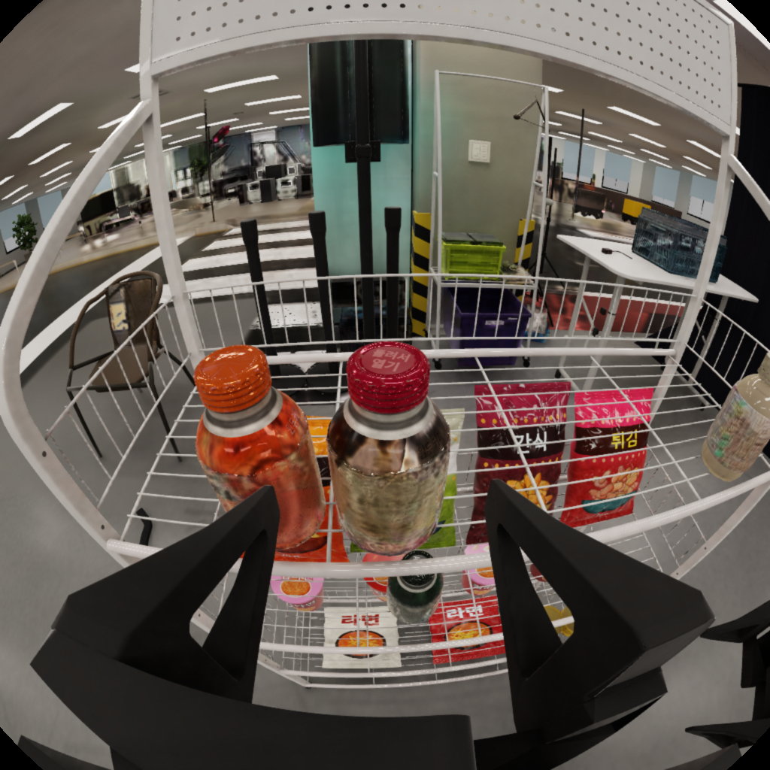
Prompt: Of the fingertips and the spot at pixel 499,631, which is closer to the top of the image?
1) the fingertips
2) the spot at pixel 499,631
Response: 1

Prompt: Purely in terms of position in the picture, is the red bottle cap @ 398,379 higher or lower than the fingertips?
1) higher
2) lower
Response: 1

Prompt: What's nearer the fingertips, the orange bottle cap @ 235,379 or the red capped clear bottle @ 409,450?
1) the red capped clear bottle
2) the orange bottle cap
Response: 1

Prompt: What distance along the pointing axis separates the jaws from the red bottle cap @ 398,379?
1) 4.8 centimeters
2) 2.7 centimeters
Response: 1

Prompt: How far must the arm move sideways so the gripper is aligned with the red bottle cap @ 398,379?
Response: Right by 0.7 centimeters

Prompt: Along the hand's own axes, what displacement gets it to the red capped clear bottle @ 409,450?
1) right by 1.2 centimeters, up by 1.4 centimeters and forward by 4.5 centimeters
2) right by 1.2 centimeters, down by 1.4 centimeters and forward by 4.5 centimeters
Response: 2

